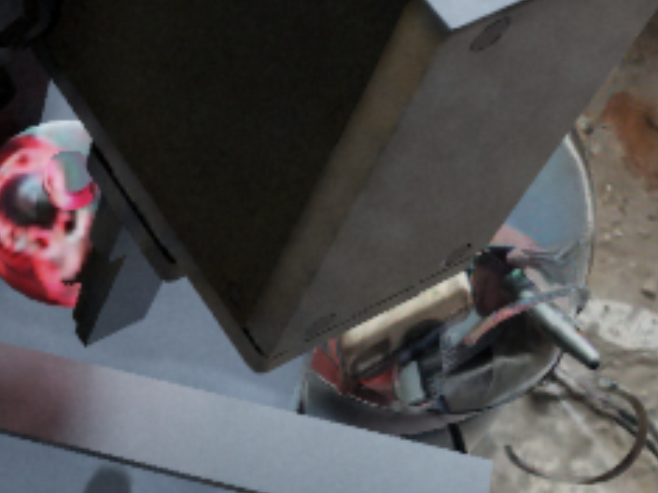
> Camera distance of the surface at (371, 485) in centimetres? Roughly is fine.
The depth is 35 cm.
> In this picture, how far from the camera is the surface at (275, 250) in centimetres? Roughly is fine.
Close to 21 cm.
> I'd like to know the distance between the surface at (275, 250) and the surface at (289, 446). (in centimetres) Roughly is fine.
About 15 cm apart.
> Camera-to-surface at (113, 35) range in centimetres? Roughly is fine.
22 cm.
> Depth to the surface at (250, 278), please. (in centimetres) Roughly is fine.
It's 22 cm away.
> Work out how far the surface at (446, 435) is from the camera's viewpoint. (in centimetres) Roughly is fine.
Its depth is about 102 cm.
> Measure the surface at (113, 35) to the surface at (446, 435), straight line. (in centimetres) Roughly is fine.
~81 cm
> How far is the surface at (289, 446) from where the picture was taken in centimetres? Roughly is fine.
Maybe 35 cm.
